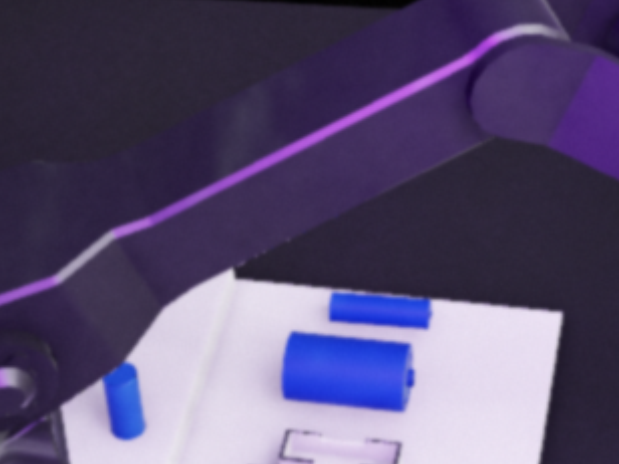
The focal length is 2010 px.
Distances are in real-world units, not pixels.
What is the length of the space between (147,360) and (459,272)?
0.570 ft

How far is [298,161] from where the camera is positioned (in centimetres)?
62.1

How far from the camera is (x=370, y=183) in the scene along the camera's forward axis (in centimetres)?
63.5

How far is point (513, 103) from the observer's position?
2.042 feet

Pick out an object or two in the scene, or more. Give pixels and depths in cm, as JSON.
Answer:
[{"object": "thin blue rod", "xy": [417, 310], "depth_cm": 98.8}, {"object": "thick blue cylinder", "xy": [348, 372], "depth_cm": 93.8}, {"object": "blue peg", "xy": [125, 412], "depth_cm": 92.0}]

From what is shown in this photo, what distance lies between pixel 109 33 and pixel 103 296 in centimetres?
59.9

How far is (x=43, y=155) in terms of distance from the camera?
3.683 feet

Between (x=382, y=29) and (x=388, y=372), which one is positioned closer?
(x=382, y=29)

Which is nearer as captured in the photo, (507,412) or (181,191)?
(181,191)

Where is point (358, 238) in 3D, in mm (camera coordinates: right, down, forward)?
(26, 3, 1060)

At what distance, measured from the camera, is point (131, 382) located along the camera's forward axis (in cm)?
91.0

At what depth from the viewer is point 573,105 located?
62.9cm

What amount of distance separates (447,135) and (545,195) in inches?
17.94

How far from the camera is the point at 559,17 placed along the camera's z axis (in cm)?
67.5

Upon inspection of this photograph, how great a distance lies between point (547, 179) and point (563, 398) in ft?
0.535

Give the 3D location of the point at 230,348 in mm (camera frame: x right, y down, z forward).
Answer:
(-39, 58, 993)

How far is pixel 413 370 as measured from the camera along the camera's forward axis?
3.108ft

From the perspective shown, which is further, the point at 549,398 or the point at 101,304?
the point at 549,398
